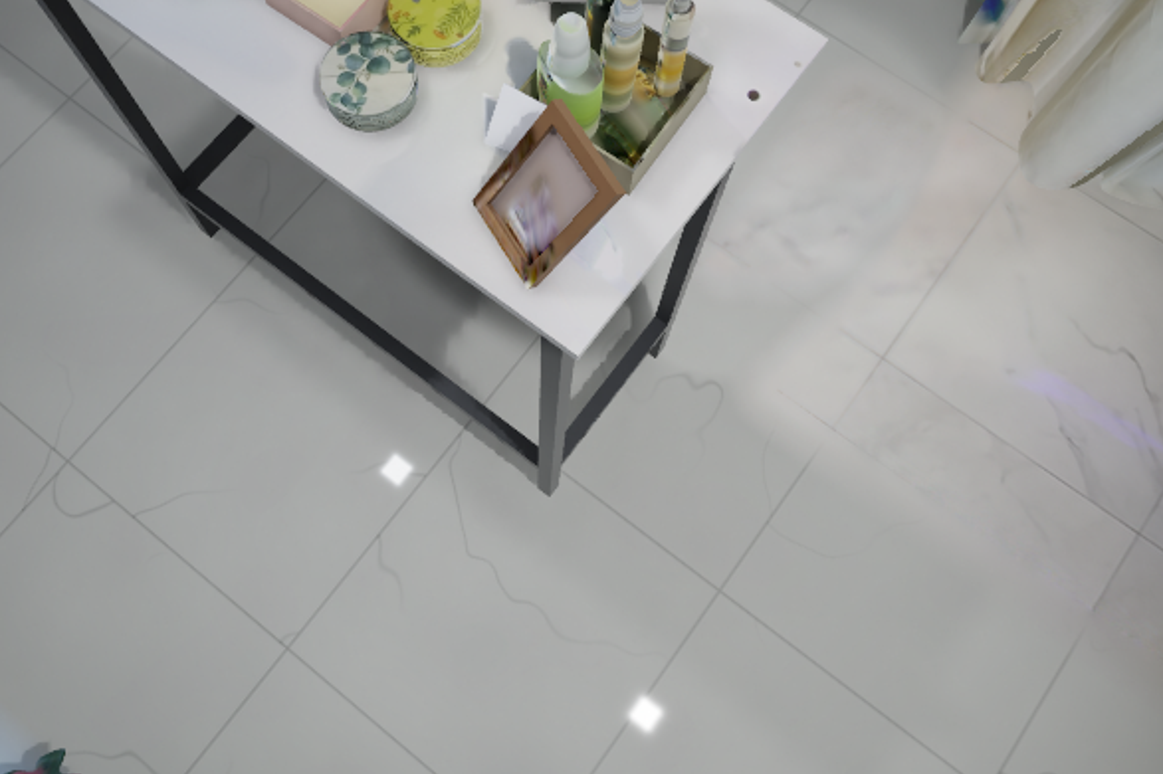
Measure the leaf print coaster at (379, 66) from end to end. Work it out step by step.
Actual span ~ 10.2 cm
Opposite edges: (318, 74), (416, 74)
Span in pixels = 416 - 318 = 98 px
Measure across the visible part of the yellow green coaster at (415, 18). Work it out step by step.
Actual span ~ 10.1 cm
Opposite edges: (386, 9), (480, 9)
Span in pixels = 480 - 386 = 94 px
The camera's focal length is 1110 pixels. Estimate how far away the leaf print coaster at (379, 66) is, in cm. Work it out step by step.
Distance = focal length * actual span / span in pixels = 1110 * 10.2 / 98 = 115.5 cm
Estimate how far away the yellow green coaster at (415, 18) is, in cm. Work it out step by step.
Distance = focal length * actual span / span in pixels = 1110 * 10.1 / 94 = 119.3 cm
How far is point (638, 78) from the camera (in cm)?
119.5
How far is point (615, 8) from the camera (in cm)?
102.7
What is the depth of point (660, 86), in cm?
117.0
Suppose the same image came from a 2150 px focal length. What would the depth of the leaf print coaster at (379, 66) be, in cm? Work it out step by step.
Distance = focal length * actual span / span in pixels = 2150 * 10.2 / 98 = 223.8 cm
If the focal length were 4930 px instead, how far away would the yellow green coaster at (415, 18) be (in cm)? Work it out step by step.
Distance = focal length * actual span / span in pixels = 4930 * 10.1 / 94 = 529.7 cm
